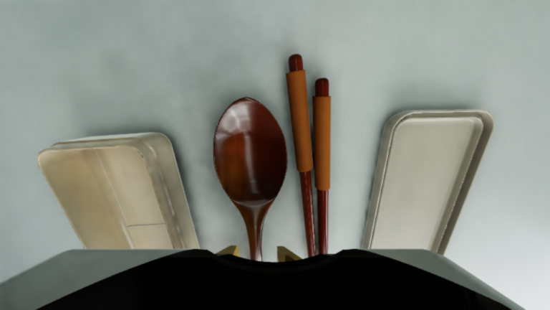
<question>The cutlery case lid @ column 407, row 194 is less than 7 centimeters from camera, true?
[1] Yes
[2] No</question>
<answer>2</answer>
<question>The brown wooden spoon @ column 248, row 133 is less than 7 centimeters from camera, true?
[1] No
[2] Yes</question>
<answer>1</answer>
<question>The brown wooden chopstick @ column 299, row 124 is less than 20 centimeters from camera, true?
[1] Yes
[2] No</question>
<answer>1</answer>
